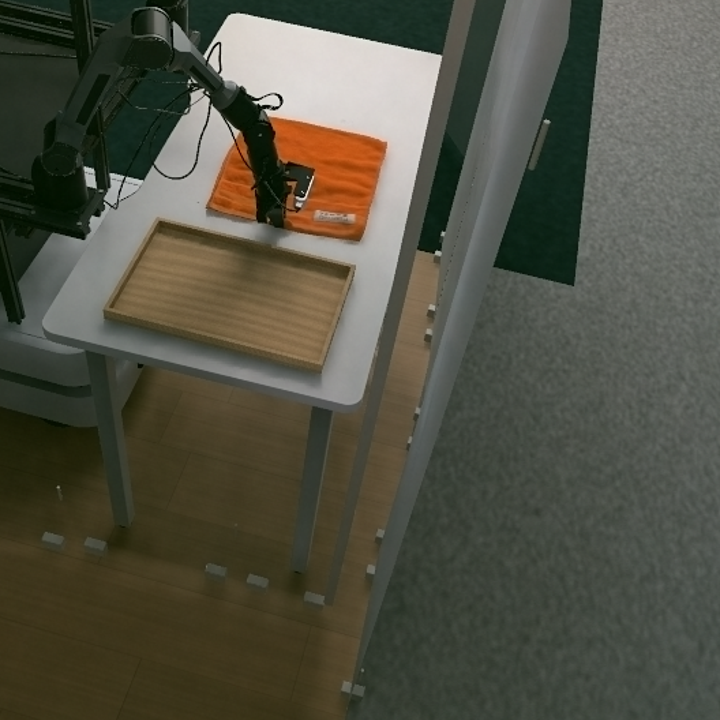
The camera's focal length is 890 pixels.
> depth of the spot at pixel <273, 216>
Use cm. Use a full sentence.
From the lens, the spot at pixel <273, 216> is about 179 cm away.
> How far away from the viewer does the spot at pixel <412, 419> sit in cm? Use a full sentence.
The spot at pixel <412, 419> is at a depth of 251 cm.
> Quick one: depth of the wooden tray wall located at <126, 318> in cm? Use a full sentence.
From the lens, the wooden tray wall located at <126, 318> is about 160 cm away.
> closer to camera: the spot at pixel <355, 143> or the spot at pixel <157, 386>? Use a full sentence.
Between the spot at pixel <355, 143> and the spot at pixel <157, 386>, the one more in the foreground is the spot at pixel <355, 143>.
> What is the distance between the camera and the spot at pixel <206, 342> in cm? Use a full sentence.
From the viewpoint of this photo, the spot at pixel <206, 342> is 160 cm away.
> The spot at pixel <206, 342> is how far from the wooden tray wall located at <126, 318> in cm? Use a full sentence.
The direct distance between the wooden tray wall located at <126, 318> and the spot at pixel <206, 342> works out to 15 cm.
